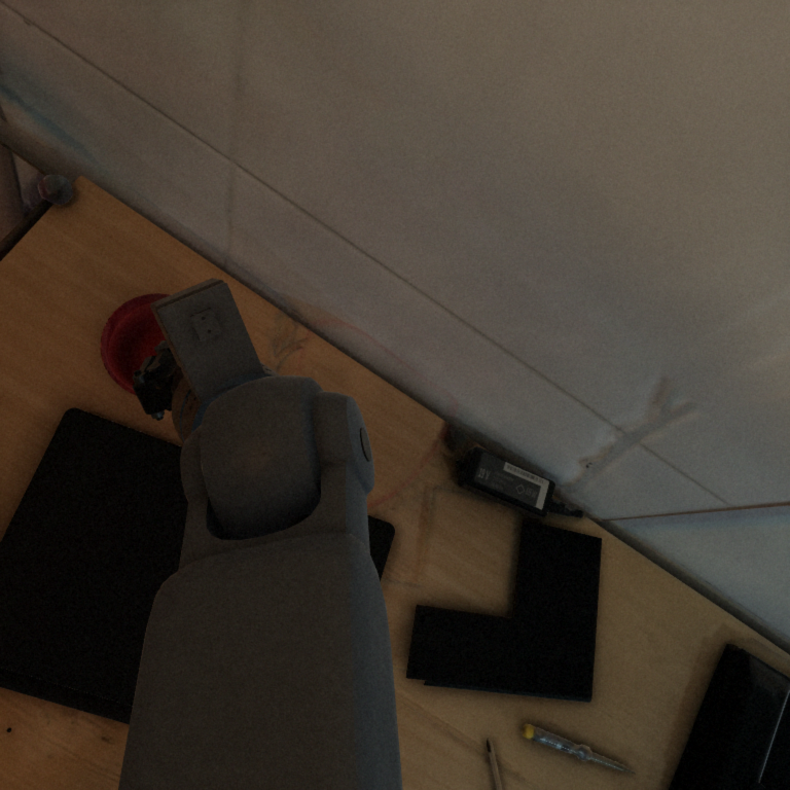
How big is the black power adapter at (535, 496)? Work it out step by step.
Physical size ≈ 15.8 cm
Edge pixels: (456, 461), (582, 517)
Apparent size = sqrt((582 - 456)^2 + (517 - 461)^2) = 138 px
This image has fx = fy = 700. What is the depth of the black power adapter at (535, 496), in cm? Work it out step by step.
Distance = focal length * physical size / apparent size = 700 * 15.8 / 138 = 80.1 cm
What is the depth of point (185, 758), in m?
0.252
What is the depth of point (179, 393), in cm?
44.1
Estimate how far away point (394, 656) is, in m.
0.707
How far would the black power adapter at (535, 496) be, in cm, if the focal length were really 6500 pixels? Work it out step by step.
Distance = focal length * physical size / apparent size = 6500 * 15.8 / 138 = 744.2 cm
